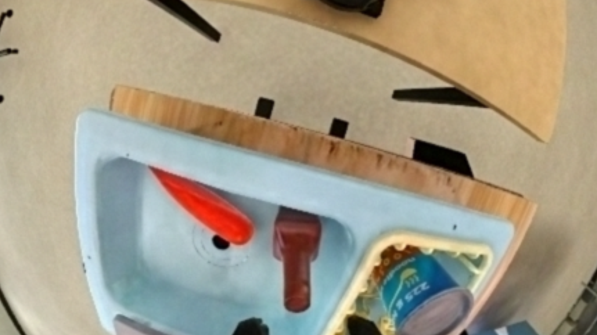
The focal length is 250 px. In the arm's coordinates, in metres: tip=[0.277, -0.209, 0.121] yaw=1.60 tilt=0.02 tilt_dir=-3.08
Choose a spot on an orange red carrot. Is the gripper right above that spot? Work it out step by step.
Orange red carrot: at (208, 205)
Going straight down, the gripper lands at: (305, 296)
Gap right in the image ≈ -0.074 m
Gap up in the image ≈ 0.027 m
Image right, in the arm's axes = (cos(yaw), sin(yaw)) = (cos(1.60), sin(1.60)) = (-0.029, 1.000)
Image up, in the arm's axes = (-sin(yaw), cos(yaw)) = (-1.000, -0.029)
Move = gap right · image right + gap up · image up = -0.074 · (-0.029, 1.000) + 0.027 · (-1.000, -0.029) = (-0.025, -0.075) m
Target = tip + move = (0.277, -0.209) + (-0.025, -0.075) = (0.252, -0.284) m
Distance to move = √((-0.025)² + (-0.075)²) = 0.079 m
Lined up (within 0.02 m)? 0.079 ≥ 0.02, so no
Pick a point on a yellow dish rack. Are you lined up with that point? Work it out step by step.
Yellow dish rack: at (398, 240)
Going straight down, the gripper lands at: (305, 296)
Gap right in the image ≈ 0.063 m
Gap up in the image ≈ 0.020 m
Image right, in the arm's axes = (cos(yaw), sin(yaw)) = (cos(1.60), sin(1.60)) = (-0.029, 1.000)
Image up, in the arm's axes = (-sin(yaw), cos(yaw)) = (-1.000, -0.029)
Move = gap right · image right + gap up · image up = 0.063 · (-0.029, 1.000) + 0.020 · (-1.000, -0.029) = (-0.022, 0.062) m
Target = tip + move = (0.277, -0.209) + (-0.022, 0.062) = (0.255, -0.147) m
Distance to move = √((-0.022)² + 0.062²) = 0.066 m
Lined up (within 0.02 m)? 0.066 ≥ 0.02, so no
